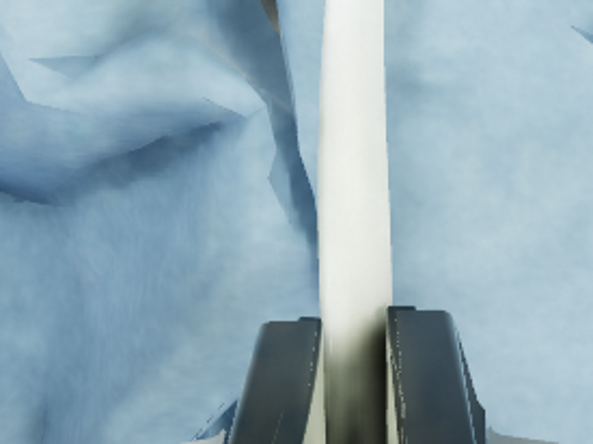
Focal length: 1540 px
- what depth is the plastic spoon seen at (x=356, y=177) at
(A) 0.106 metres (B) 0.167 metres (C) 0.067 metres
- (B)
- Estimate how far from the lens the surface at (x=205, y=233) is.
(A) 0.220 metres (B) 0.470 metres (C) 2.147 metres (D) 1.005 metres
- (A)
- Distance of the surface at (x=214, y=294) from the lens?
(A) 0.217 metres (B) 0.340 metres (C) 0.138 metres
- (A)
- Tell me the distance from the camera to the surface at (x=91, y=29).
(A) 0.227 metres (B) 0.372 metres
- (A)
